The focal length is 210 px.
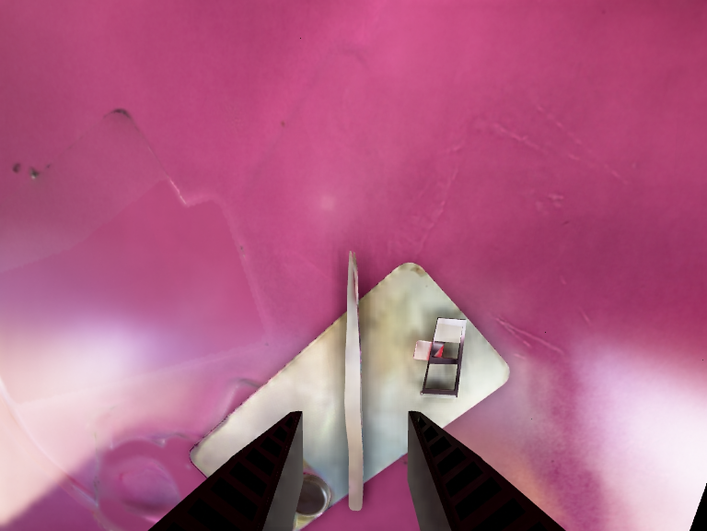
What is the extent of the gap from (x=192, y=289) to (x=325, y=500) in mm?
131

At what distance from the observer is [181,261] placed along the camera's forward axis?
0.105 meters

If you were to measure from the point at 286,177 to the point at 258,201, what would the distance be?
18mm

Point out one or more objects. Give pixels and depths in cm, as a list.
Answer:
- tweezers (354, 497): 11.0 cm
- sim tray (456, 332): 9.5 cm

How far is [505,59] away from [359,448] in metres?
0.183

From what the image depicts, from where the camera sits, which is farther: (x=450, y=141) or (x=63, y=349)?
(x=63, y=349)

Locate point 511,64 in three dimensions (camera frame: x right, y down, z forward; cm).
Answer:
(6.3, -8.0, 8.4)

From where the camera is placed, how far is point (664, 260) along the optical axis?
0.089m

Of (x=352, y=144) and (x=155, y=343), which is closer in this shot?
(x=352, y=144)

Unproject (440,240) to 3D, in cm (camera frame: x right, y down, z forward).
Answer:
(3.9, -1.1, 9.5)

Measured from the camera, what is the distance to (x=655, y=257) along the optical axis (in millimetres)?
89

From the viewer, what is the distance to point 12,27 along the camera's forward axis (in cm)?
9.6

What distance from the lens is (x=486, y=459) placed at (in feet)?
0.351

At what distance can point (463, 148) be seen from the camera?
89 mm

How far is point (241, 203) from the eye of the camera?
0.099 m

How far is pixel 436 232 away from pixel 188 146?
0.396 feet

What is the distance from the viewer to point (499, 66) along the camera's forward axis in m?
0.084
